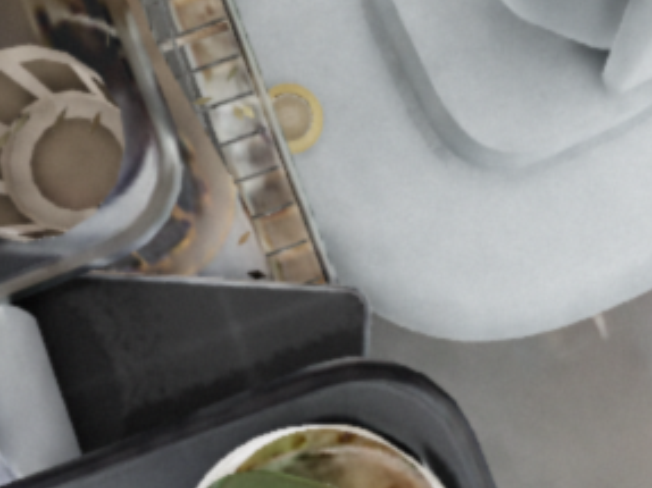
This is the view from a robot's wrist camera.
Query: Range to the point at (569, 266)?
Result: 0.630 metres.
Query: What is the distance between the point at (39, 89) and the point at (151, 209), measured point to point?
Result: 0.080 metres.
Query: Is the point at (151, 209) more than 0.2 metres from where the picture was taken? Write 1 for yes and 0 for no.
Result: 1
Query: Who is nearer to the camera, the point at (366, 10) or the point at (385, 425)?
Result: The point at (385, 425).
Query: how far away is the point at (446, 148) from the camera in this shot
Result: 0.621 metres.
